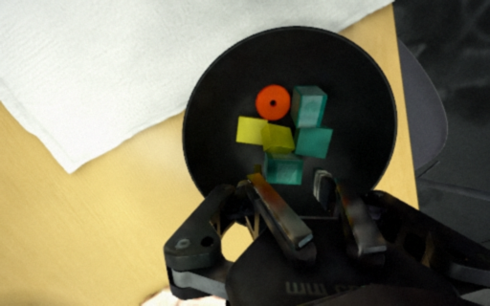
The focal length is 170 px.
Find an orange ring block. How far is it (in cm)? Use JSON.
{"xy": [284, 98], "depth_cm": 17.9}
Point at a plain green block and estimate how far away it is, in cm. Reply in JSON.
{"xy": [311, 144], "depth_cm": 17.7}
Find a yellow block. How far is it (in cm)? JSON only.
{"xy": [253, 133], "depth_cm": 19.4}
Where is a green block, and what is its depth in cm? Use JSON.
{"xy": [275, 168], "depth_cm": 17.4}
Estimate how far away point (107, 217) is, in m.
0.256
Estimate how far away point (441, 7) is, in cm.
95.8
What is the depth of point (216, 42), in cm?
17.7
